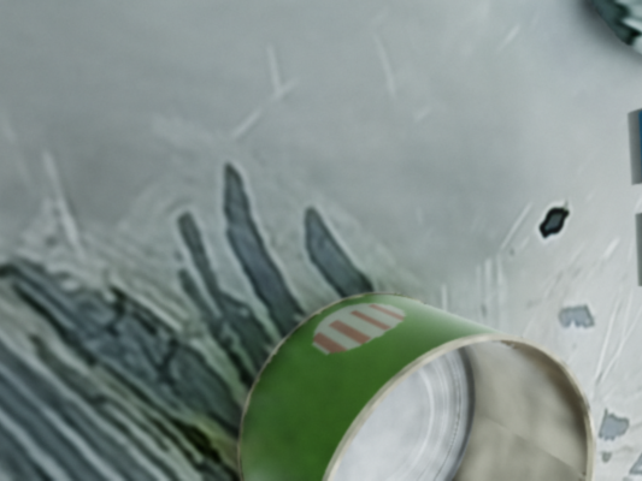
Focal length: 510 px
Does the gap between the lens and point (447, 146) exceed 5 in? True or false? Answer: true
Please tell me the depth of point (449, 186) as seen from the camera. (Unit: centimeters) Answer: 19.8 cm
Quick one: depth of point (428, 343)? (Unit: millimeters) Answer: 137 mm
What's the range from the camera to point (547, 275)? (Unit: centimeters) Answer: 22.7 cm
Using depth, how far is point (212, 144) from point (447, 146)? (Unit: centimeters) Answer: 9.0 cm
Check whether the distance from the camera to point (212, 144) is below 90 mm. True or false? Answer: false
